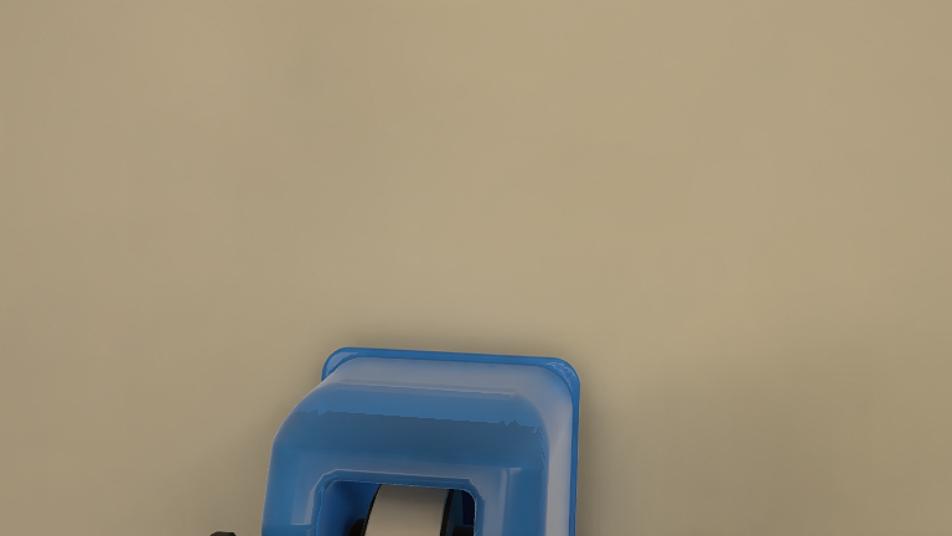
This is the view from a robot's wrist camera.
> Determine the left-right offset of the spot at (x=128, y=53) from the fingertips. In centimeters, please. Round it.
9 cm to the left
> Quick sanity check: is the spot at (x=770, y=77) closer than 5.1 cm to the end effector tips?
No
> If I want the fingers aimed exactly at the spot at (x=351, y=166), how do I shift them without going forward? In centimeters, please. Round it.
3 cm to the left, then 5 cm up
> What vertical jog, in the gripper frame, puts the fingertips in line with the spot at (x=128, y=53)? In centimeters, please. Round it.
7 cm up
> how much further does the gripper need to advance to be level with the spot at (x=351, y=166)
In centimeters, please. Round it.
7 cm
